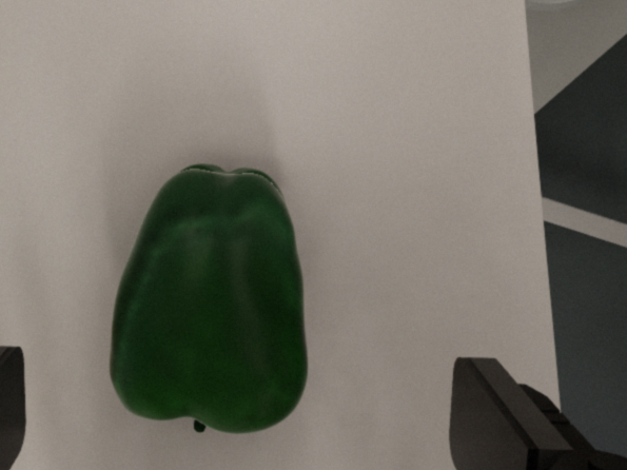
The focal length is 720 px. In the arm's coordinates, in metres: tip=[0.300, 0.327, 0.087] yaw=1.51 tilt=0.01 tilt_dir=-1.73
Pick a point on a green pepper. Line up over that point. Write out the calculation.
Green pepper: pixel (201, 360)
Where the gripper would land: (242, 264)
Gap right in the image ≈ -0.014 m
Gap up in the image ≈ -0.033 m
Image right, in the arm's axes = (cos(yaw), sin(yaw)) = (cos(1.51), sin(1.51)) = (0.061, 0.998)
Image up, in the arm's axes = (-sin(yaw), cos(yaw)) = (-0.998, 0.061)
Move = gap right × image right + gap up × image up = -0.014 × (0.061, 0.998) + (-0.033) × (-0.998, 0.061) = (0.032, -0.016) m
Target = tip + move = (0.300, 0.327) + (0.032, -0.016) = (0.332, 0.311) m
Length of the move = √(0.032² + (-0.016)²) = 0.036 m
Lined up before the move (within 0.02 m)? 0.036 ≥ 0.02, so no
